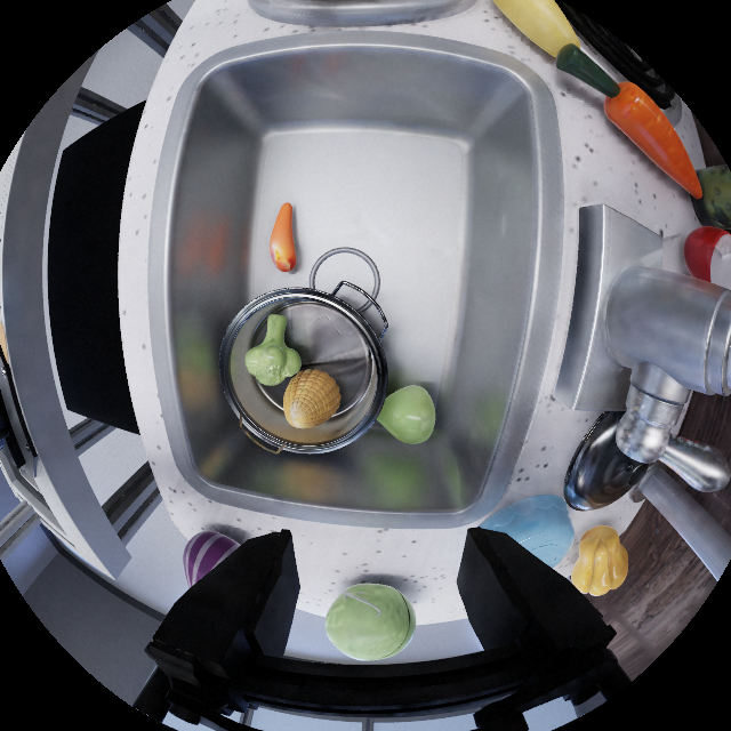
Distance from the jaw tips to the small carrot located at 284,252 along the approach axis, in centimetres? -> 8.8 centimetres forward.
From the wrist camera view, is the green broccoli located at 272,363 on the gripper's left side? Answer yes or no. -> Yes
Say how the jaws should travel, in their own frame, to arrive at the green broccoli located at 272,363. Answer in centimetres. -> Using the gripper's own axes, the move from the fingertips to the green broccoli located at 272,363 is 5.5 centimetres left, 5.5 centimetres up and 8.3 centimetres forward.
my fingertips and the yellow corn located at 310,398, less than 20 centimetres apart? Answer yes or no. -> Yes
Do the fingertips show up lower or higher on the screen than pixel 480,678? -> In the picture, the fingertips appear higher than pixel 480,678.
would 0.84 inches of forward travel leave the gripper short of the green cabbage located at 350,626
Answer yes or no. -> Yes
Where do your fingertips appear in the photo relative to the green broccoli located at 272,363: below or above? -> The fingertips appear below the green broccoli located at 272,363 in the photo.
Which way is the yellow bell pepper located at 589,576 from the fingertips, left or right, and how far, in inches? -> For the yellow bell pepper located at 589,576: 6.5 inches right.
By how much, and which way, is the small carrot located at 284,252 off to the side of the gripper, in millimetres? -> 51 millimetres left to line up with the small carrot located at 284,252.
